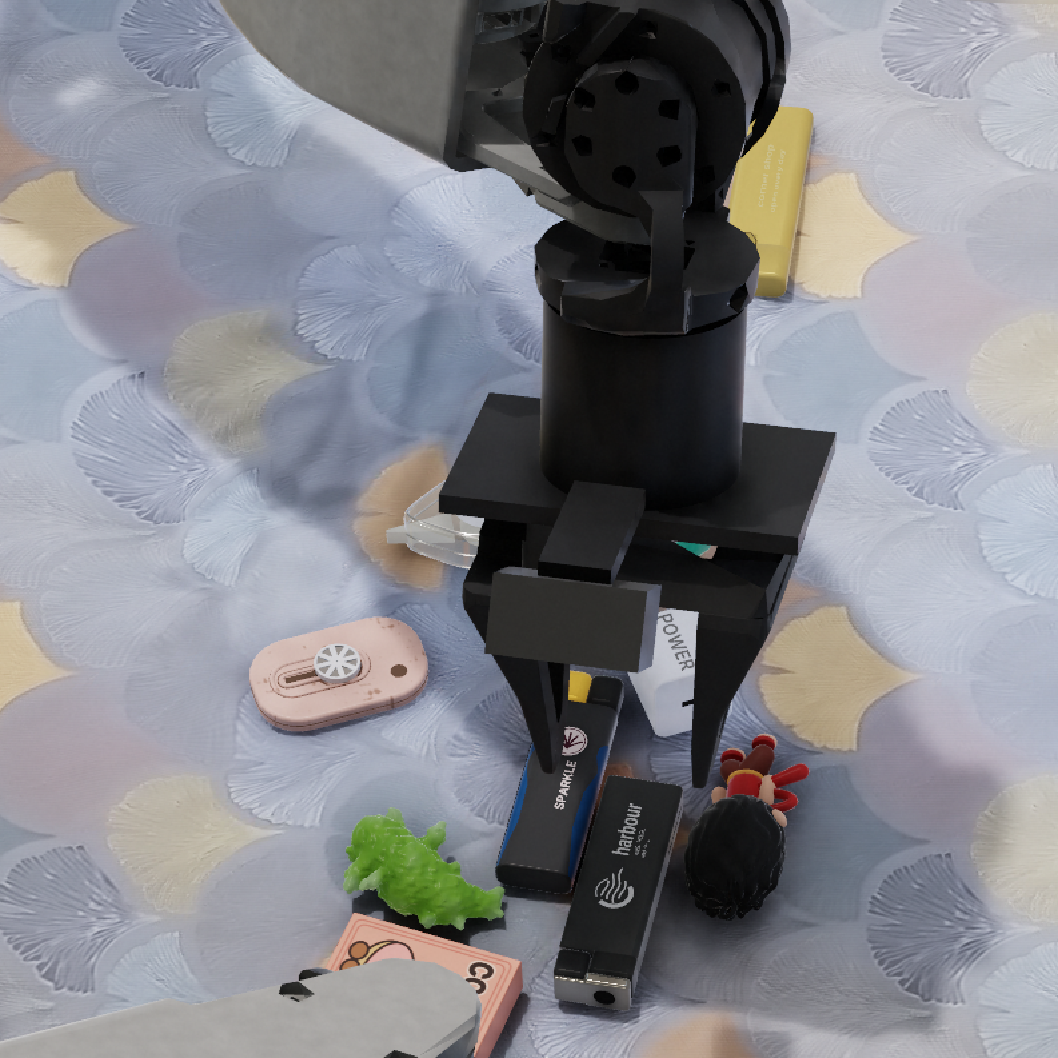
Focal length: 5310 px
Quick one: depth of the black disposable lighter at 615,846? Measure in meters. Leave out the unit.

1.60

Would the black disposable lighter at 615,846 go between two walls 0.05 metres apart?

Yes

